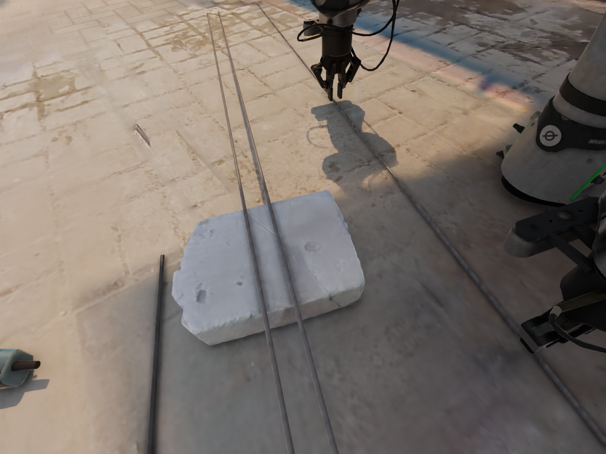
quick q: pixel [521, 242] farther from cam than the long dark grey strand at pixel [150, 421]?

nope

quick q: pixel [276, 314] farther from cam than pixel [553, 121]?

nope

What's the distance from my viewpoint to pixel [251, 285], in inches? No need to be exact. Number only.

16

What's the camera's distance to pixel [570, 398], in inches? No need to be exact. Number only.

15

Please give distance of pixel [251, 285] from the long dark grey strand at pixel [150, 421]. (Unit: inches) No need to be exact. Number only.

8

